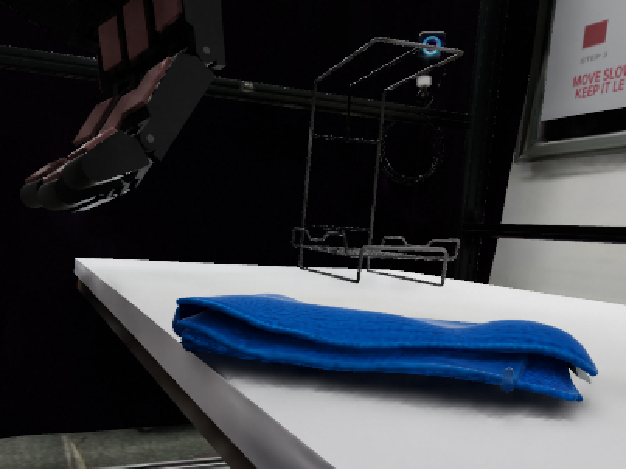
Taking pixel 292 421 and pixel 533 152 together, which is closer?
pixel 292 421

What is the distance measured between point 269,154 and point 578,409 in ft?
6.012

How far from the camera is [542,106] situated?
206.4cm

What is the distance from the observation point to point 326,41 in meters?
2.078

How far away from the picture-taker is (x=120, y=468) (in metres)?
1.413

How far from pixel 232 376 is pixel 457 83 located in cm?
203.0

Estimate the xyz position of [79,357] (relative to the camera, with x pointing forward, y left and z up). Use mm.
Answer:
(1694, 712, -375)

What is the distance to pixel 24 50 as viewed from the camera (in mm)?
1260

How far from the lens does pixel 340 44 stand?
212.4 cm

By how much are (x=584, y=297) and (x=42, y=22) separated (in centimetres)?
177.0

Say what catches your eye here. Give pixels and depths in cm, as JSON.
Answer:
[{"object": "wire rack", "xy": [390, 41], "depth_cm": 68.8}, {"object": "blue folded towel", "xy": [313, 334], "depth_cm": 21.8}]

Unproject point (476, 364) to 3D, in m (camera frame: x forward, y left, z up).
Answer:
(0.212, -0.055, -0.046)

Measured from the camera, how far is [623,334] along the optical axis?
427 mm

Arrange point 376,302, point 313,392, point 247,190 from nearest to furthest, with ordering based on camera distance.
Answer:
point 313,392 → point 376,302 → point 247,190

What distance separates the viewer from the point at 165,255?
72.53 inches

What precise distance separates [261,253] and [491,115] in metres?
0.806

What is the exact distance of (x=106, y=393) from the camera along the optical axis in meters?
1.738

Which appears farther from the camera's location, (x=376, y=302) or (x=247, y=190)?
(x=247, y=190)
